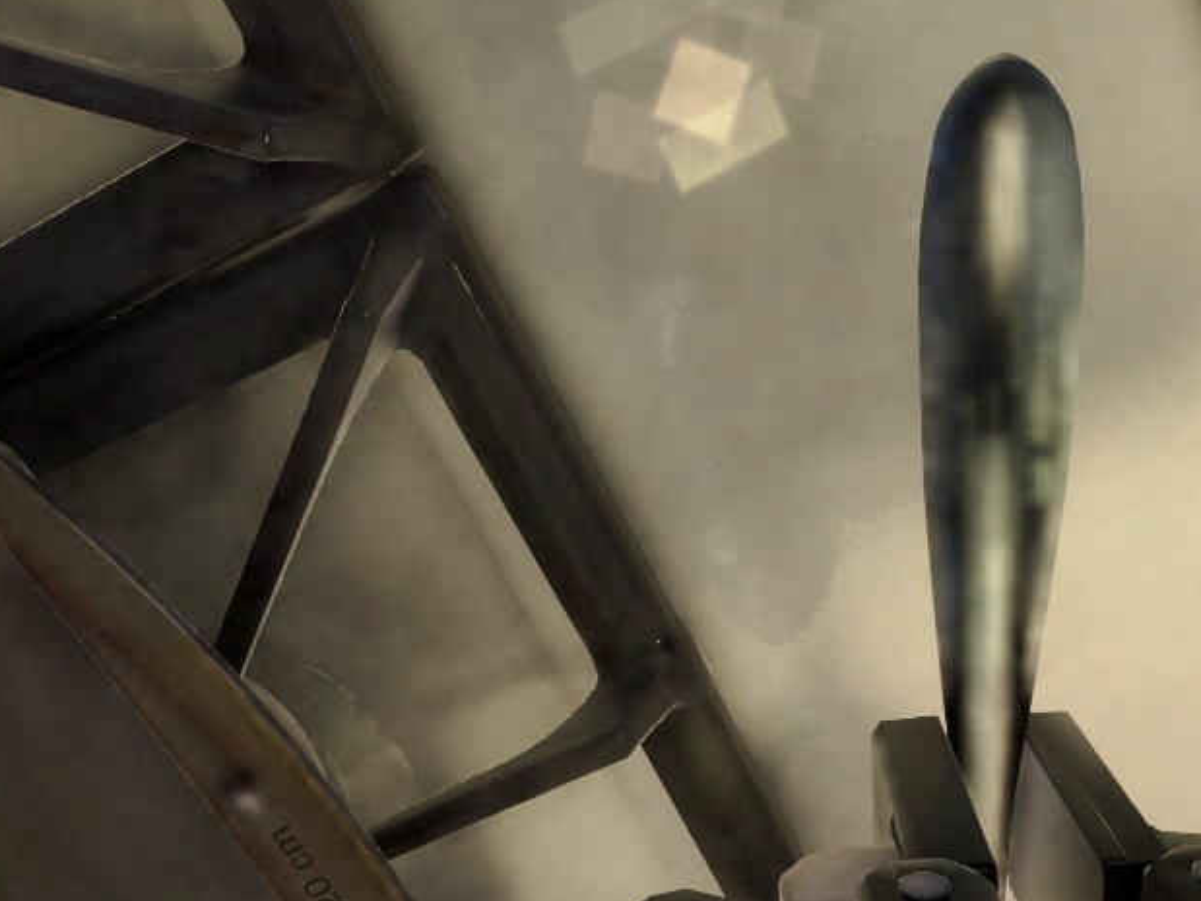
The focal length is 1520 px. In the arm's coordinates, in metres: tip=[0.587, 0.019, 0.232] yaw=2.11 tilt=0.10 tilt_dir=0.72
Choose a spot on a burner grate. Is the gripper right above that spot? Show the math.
Burner grate: at (280, 148)
Spot straight below the gripper: (829, 427)
Gap right in the image ≈ -0.095 m
Gap up in the image ≈ 0.061 m
Image right, in the arm's axes = (cos(yaw), sin(yaw)) = (cos(2.11), sin(2.11)) = (-0.513, 0.858)
Image up, in the arm's axes = (-sin(yaw), cos(yaw)) = (-0.858, -0.513)
Move = gap right · image right + gap up · image up = -0.095 · (-0.513, 0.858) + 0.061 · (-0.858, -0.513) = (-0.004, -0.113) m
Goal = tip + move = (0.587, 0.019) + (-0.004, -0.113) = (0.583, -0.094) m
Length of the move = √((-0.004)² + (-0.113)²) = 0.113 m
Lined up (within 0.02 m)? 0.113 ≥ 0.02, so no
